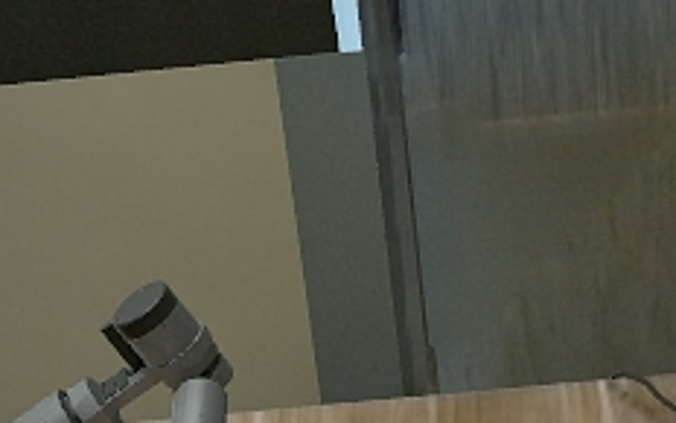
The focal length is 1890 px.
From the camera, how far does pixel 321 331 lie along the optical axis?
123.63 inches

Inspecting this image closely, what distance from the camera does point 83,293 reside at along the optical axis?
3111mm

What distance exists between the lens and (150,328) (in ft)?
4.984

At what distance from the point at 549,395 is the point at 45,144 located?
4.413 feet

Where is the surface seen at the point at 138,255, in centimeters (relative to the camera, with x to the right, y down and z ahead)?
(-32.1, 7.1, 308.1)

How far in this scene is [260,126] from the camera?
2984mm

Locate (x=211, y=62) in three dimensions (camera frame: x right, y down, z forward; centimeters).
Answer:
(-19.6, -23.0, 297.3)

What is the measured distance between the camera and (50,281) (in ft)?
10.175

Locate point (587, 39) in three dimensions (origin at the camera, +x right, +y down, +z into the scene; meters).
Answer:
(0.395, -0.273, 3.004)

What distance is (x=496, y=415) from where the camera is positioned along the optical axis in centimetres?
184.2

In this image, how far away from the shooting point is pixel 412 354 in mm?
3231

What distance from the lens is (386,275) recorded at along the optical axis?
3.096 m

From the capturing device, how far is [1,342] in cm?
315.0
